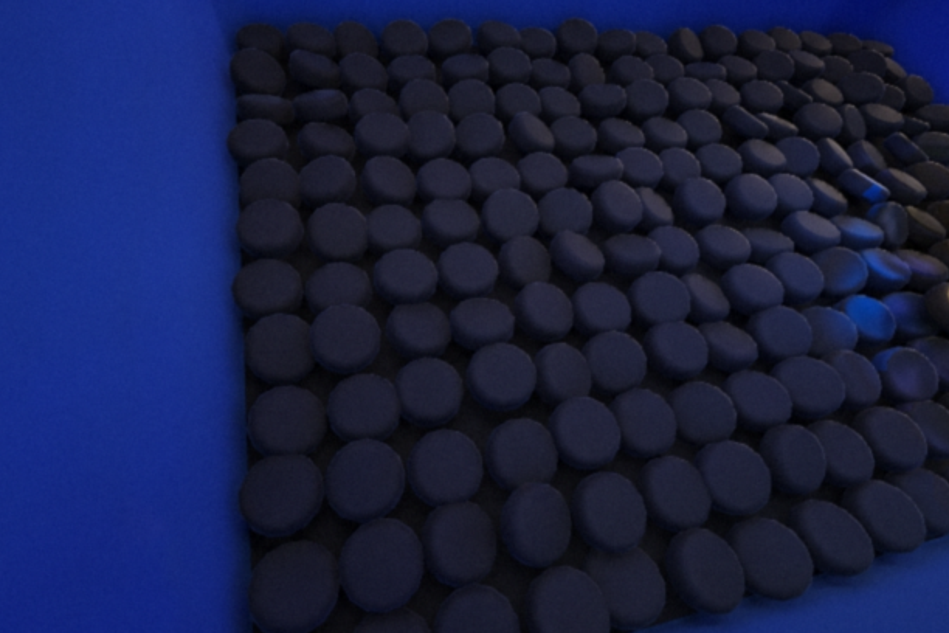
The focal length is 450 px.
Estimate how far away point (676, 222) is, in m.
0.309
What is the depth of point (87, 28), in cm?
12.8
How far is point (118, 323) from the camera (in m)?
0.120
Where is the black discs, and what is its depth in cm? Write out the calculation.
Pixel: (616, 259)
Endpoints: (614, 158), (639, 333)
Size in the image = sqrt((639 - 614)^2 + (333 - 158)^2) = 177 px
Physical size: about 11.5 cm
Distance from the camera = focal length * physical size / size in the image = 450 * 11.5 / 177 = 29.2 cm
